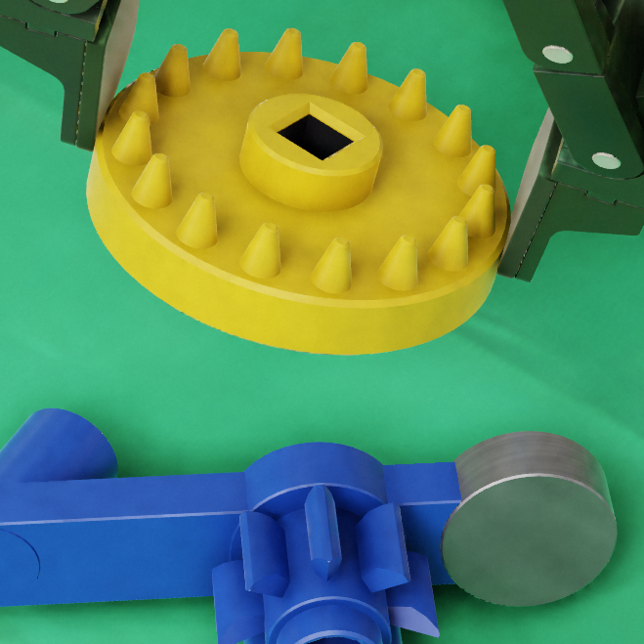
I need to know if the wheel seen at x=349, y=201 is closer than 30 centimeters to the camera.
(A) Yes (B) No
B

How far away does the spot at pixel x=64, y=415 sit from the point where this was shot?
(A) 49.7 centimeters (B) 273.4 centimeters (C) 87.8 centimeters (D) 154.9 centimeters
A

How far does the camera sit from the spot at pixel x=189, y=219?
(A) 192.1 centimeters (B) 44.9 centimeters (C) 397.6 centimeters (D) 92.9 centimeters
B

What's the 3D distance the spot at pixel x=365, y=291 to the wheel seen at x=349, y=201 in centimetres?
1.9 centimeters.

